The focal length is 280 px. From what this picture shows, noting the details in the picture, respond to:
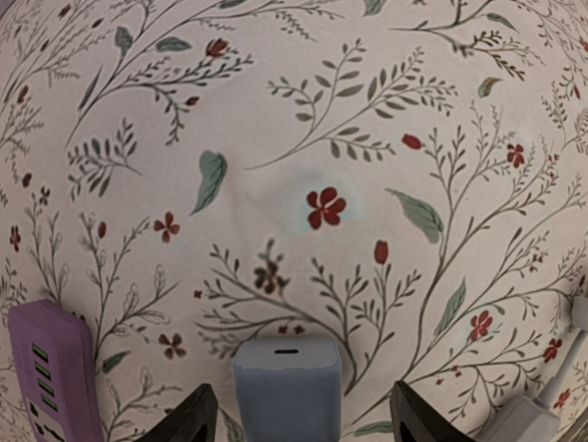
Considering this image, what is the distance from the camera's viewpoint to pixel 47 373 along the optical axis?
82mm

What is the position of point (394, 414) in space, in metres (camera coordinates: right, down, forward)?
(0.034, 0.069, 0.077)

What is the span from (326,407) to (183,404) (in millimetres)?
47

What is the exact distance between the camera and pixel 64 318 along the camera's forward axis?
0.341 ft

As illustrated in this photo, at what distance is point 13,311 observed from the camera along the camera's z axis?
8.4cm

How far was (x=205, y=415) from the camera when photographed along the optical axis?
7.4 centimetres

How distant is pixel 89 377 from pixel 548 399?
0.258m

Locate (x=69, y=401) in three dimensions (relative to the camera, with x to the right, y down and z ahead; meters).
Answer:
(-0.115, 0.090, 0.086)

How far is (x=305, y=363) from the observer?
3.31 inches

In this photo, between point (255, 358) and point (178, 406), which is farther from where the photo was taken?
point (255, 358)

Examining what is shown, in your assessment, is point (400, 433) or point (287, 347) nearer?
point (400, 433)

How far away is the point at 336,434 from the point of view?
0.080 m

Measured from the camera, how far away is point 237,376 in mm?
81

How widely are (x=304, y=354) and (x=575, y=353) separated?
0.532 ft

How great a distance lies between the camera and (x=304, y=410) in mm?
79

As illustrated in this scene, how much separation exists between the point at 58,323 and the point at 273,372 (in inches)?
4.43

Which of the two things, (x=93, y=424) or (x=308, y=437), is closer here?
(x=308, y=437)
